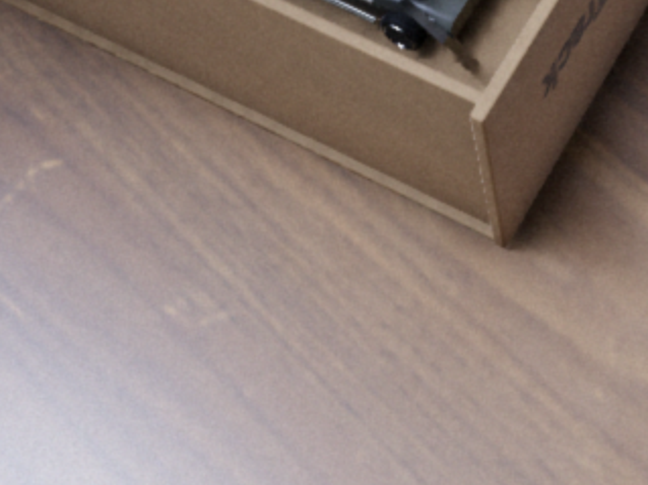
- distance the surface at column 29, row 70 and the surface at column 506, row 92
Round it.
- ~0.14 metres
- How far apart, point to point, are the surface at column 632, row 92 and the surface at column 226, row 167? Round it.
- ~0.10 metres
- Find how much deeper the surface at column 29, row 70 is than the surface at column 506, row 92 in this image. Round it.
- ~0.10 metres
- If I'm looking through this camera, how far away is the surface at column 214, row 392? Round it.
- ~0.32 metres
